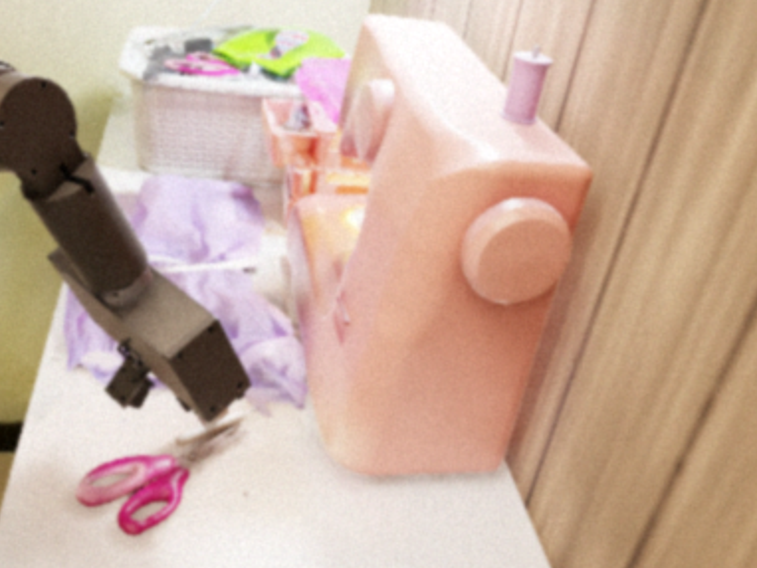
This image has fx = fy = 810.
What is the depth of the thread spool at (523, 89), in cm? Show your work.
Actual size ≈ 4.8 cm
Endpoints: (515, 122), (532, 59)
Apparent size = √((532 − 515)² + (122 − 59)²) = 65 px
Distance from the camera = focal length × actual size / apparent size = 810 × 4.8 / 65 = 59.8 cm
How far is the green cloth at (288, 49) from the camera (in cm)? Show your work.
Actual size ≈ 19.9 cm
Endpoints: (212, 49), (344, 49)
Apparent size = 344 − 212 = 132 px
Distance from the camera = focal length × actual size / apparent size = 810 × 19.9 / 132 = 122.1 cm
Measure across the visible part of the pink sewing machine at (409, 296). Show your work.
Actual size ≈ 37.3 cm
Endpoints: (352, 470), (485, 65)
Apparent size = √((485 − 352)² + (470 − 65)²) = 426 px
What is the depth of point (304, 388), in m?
0.791
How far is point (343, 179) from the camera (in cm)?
103.3
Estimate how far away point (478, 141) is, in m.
0.574
